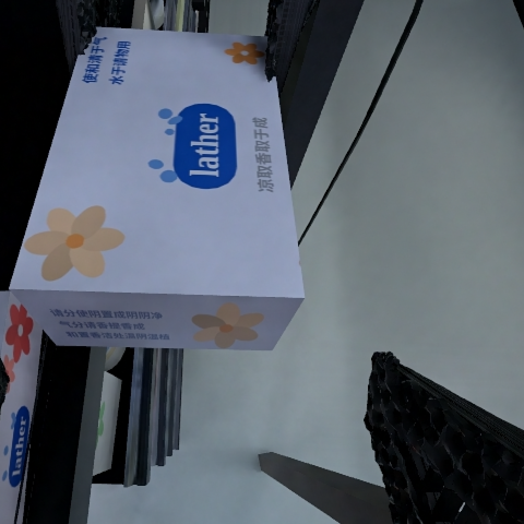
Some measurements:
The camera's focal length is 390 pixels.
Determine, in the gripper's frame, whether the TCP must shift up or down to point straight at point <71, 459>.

down

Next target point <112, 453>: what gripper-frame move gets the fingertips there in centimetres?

left by 7.6, down by 23.7, forward by 15.0

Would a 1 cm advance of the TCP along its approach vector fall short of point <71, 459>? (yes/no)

yes

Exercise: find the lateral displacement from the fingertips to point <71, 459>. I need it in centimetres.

left by 4.6

